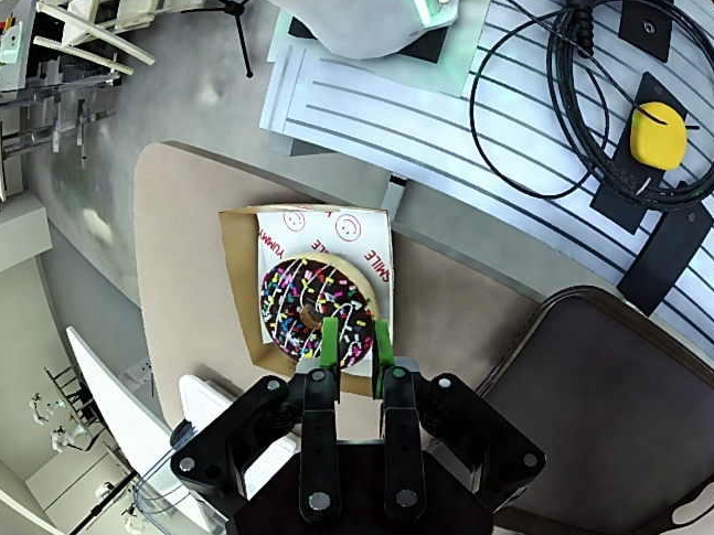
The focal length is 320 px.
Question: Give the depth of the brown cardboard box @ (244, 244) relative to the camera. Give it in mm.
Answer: It's 243 mm away.

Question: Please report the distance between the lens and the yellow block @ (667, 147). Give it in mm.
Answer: I'd estimate 179 mm.

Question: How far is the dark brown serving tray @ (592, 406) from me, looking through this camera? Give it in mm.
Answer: Depth: 191 mm.

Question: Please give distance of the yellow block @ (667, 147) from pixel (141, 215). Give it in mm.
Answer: I get 558 mm.

